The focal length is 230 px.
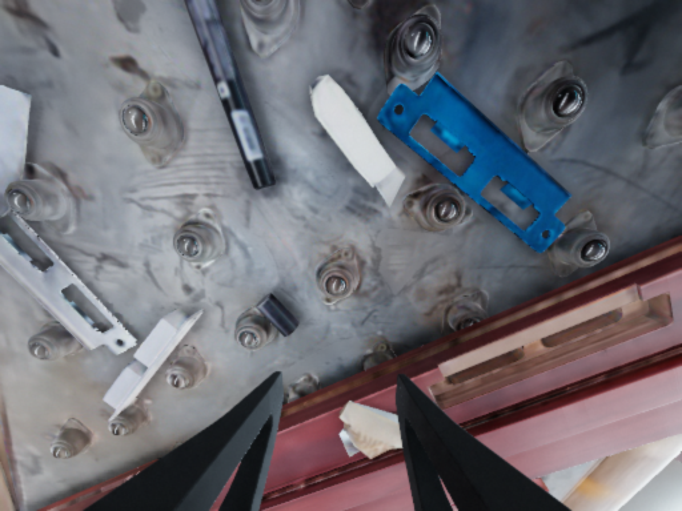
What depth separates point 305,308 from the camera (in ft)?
0.590

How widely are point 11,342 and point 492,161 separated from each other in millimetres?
393

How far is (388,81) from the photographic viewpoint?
133 mm

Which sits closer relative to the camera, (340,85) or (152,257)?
(340,85)

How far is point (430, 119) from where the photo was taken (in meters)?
0.140

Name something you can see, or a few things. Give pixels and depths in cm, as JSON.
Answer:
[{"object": "black marker pen", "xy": [224, 83], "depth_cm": 12.2}, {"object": "whitish metal strip", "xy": [163, 347], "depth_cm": 17.3}, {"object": "blue strike plate", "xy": [532, 178], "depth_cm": 14.6}, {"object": "white wrapped blade", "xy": [364, 151], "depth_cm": 14.1}, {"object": "black marker cap", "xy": [279, 312], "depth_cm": 16.6}, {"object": "silver strike plate", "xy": [17, 265], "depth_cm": 16.7}]

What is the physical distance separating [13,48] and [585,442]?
0.436 m

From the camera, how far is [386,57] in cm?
13.0

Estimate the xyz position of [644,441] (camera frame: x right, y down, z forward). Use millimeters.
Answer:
(210, 129, 162)

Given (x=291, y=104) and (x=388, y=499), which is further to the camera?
(x=388, y=499)

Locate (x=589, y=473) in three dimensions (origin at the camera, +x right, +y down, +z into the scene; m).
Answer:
(0.249, 0.219, 0.234)

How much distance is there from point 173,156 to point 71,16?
0.082 metres

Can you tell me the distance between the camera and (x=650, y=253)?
14.1 centimetres

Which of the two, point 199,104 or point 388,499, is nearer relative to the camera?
point 199,104

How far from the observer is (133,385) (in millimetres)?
184

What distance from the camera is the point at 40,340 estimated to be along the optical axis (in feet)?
0.573

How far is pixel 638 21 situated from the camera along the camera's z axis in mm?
124

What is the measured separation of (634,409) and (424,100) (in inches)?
8.80
